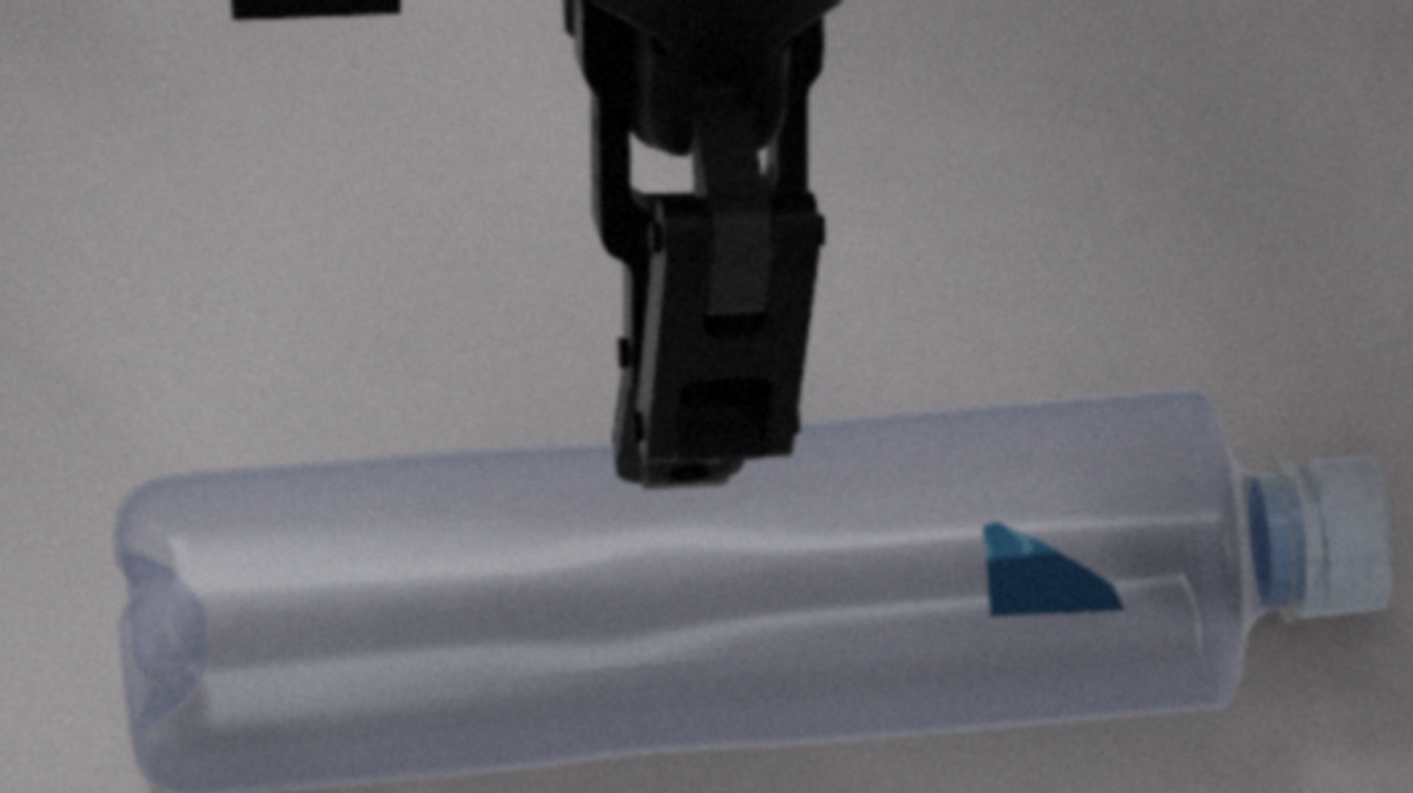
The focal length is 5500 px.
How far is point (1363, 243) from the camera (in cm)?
114.8
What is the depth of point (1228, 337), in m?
1.137
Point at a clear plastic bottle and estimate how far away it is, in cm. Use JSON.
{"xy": [452, 630], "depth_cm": 103.8}
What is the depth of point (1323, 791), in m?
1.087
